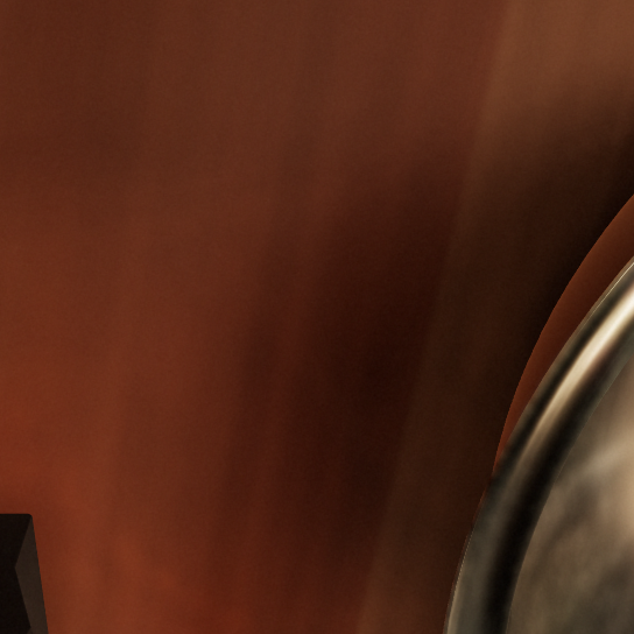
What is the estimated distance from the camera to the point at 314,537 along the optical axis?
0.134 meters

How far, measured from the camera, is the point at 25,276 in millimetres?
116

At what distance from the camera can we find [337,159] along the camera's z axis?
116 mm

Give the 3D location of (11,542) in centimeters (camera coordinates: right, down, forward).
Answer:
(-1.7, 1.3, 9.5)

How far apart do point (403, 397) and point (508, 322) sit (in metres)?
0.010

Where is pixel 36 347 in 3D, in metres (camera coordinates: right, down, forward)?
(-0.020, 0.002, 0.119)

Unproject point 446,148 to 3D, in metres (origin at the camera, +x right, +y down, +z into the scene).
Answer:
(0.009, -0.012, 0.118)

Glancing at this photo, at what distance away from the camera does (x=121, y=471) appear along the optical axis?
126 mm

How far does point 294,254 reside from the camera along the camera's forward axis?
120 millimetres

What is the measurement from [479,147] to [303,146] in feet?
0.043

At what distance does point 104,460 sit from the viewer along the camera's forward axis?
4.93 inches

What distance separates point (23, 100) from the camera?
109mm

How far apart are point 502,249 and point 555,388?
0.032 meters

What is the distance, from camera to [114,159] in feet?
0.370

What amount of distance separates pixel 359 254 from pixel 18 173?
1.00 inches

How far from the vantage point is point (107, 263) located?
117 mm
